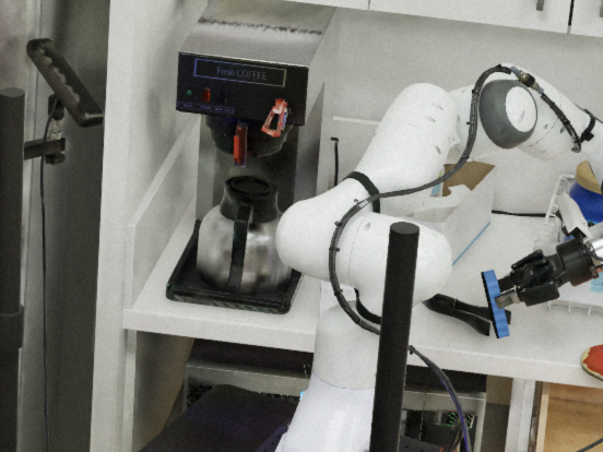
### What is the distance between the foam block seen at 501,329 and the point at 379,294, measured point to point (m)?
0.64

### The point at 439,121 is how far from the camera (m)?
3.32

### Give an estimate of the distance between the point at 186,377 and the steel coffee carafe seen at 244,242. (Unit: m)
0.26

